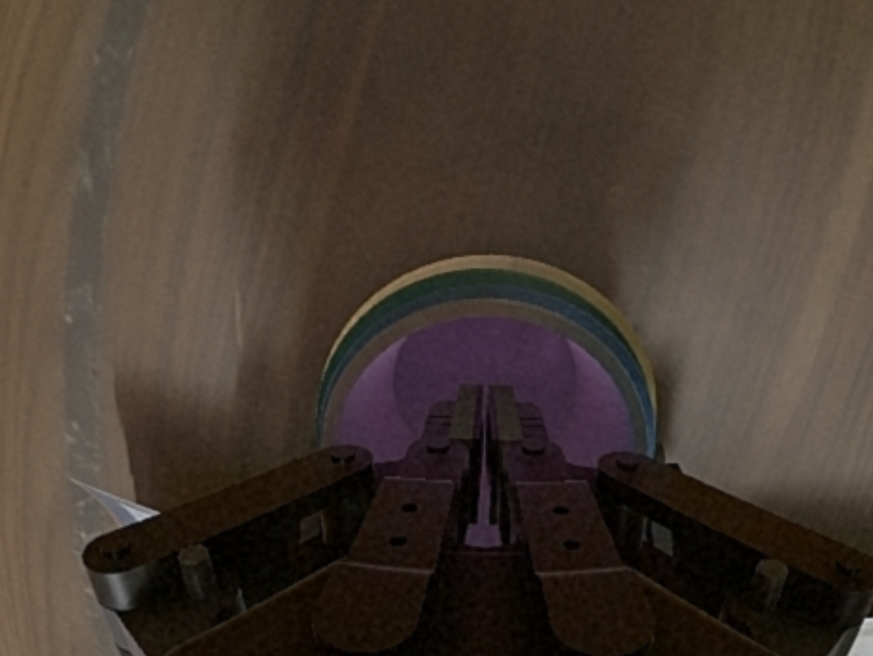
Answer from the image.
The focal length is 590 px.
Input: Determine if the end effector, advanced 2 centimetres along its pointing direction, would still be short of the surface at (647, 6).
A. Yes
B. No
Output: A
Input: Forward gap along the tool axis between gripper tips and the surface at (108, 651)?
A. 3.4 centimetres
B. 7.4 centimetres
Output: A
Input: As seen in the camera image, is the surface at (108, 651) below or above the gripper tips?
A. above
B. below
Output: B
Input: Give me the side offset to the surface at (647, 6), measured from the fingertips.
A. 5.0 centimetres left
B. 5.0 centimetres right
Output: B
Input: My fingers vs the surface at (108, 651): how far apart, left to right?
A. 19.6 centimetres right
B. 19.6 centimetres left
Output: B
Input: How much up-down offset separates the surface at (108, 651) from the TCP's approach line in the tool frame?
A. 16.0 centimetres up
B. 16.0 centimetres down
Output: B
